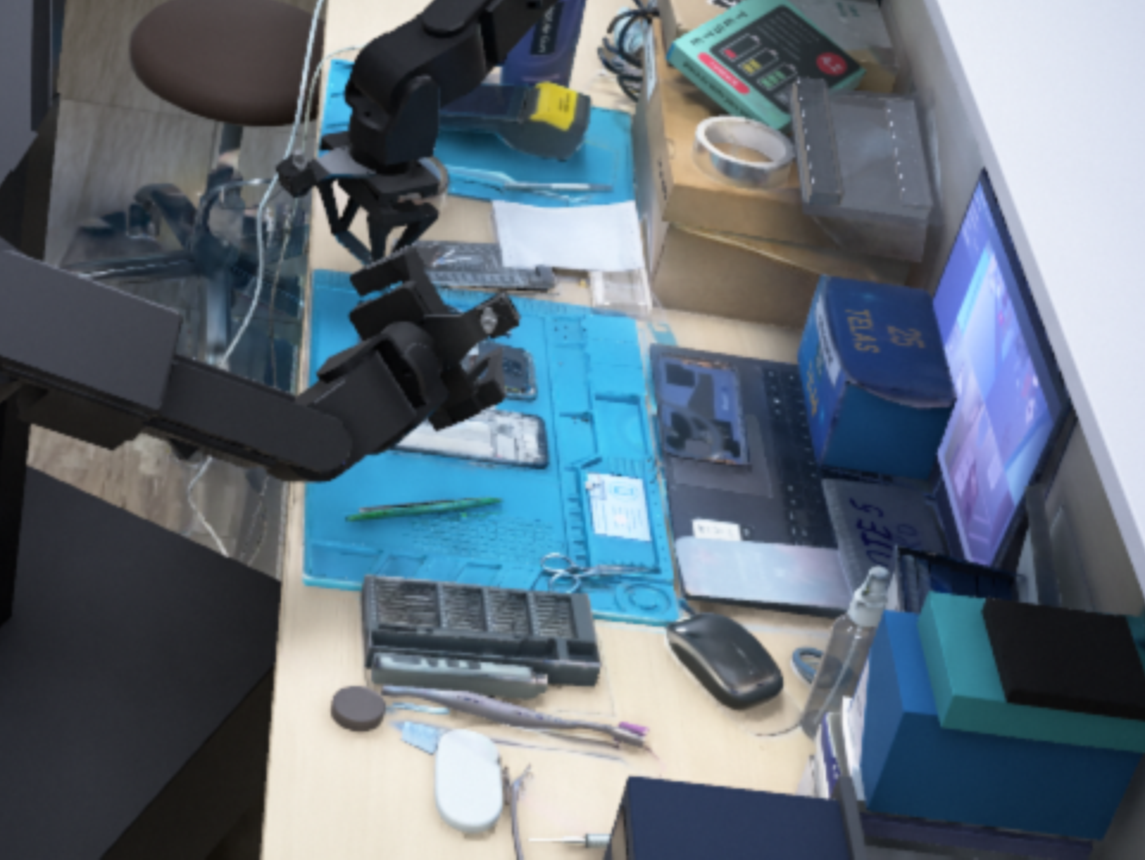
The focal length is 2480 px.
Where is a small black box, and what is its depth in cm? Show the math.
Location: (1100, 644)
Edges: (992, 649), (1144, 669)
Apparent span = √((1144 - 992)² + (669 - 649)²) = 153 px
True span ≈ 10.3 cm
Depth = focal length × true span / apparent span = 2480 × 10.3 / 153 = 167.0 cm
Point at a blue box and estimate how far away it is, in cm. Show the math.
Location: (896, 758)
Edges: (854, 695), (1113, 816)
Apparent span = √((1113 - 854)² + (816 - 695)²) = 286 px
True span ≈ 19.2 cm
Depth = focal length × true span / apparent span = 2480 × 19.2 / 286 = 166.5 cm
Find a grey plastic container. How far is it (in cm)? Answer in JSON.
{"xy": [877, 132], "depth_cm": 238.0}
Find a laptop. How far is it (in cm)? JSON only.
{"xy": [991, 287], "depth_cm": 211.8}
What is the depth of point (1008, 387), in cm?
203.6
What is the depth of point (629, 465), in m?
2.15
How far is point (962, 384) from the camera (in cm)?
214.7
